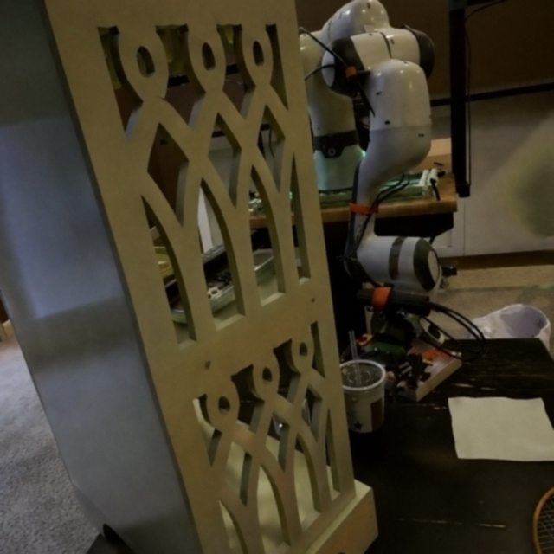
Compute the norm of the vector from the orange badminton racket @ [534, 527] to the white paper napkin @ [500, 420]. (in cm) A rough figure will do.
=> 24 centimetres
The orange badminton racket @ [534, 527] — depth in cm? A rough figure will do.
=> 65 centimetres
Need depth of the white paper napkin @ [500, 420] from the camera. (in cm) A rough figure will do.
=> 88 centimetres
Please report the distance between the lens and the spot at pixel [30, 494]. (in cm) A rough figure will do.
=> 145 centimetres
